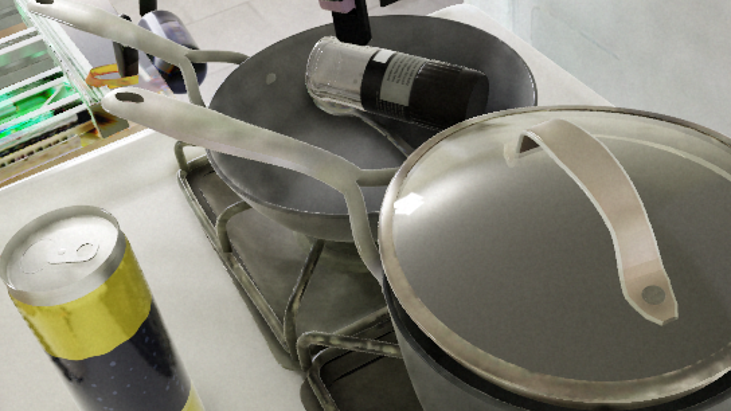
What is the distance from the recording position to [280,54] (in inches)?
23.85

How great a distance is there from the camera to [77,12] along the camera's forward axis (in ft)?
1.988

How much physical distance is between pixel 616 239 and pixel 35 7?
0.464 metres

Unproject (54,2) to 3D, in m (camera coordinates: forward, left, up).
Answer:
(0.619, 0.221, 0.144)

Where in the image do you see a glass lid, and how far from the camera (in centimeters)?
[599, 308], 31.9 centimeters

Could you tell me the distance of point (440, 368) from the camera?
335 mm

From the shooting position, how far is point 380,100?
1.833ft

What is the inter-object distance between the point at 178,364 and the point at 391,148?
0.677 ft

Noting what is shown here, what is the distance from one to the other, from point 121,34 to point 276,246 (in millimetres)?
178

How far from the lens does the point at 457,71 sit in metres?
0.543

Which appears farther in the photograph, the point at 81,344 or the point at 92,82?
the point at 92,82

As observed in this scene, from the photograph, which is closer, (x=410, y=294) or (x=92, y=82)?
(x=410, y=294)

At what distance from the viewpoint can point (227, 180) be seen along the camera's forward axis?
49.8 cm

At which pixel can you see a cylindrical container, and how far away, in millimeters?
(337, 82), 569 millimeters

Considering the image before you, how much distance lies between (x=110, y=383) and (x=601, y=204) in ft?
0.764

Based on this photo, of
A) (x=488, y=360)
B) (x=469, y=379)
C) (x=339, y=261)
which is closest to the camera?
(x=488, y=360)

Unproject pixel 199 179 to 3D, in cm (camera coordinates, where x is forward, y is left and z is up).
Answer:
(64.4, 12.2, 1.9)

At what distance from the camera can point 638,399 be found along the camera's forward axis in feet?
0.990

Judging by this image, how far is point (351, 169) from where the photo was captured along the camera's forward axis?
1.383 ft
